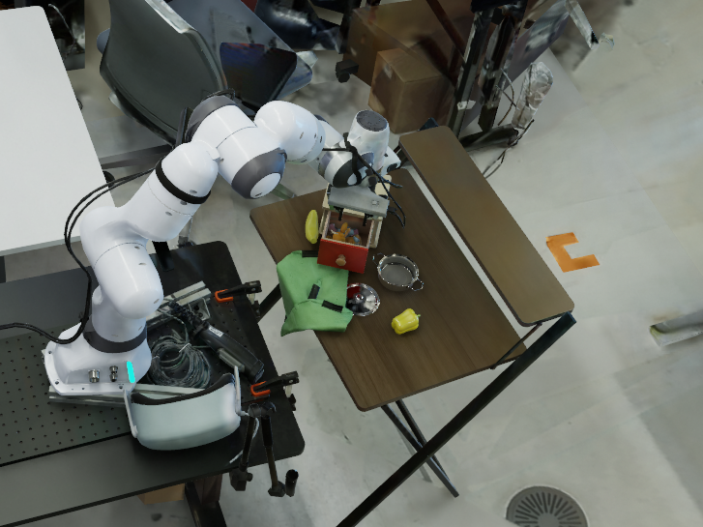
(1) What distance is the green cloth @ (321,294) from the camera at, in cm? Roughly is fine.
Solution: Approx. 311 centimetres
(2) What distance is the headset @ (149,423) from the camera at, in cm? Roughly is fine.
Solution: Approx. 267 centimetres
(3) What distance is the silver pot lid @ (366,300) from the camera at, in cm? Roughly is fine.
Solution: Approx. 312 centimetres
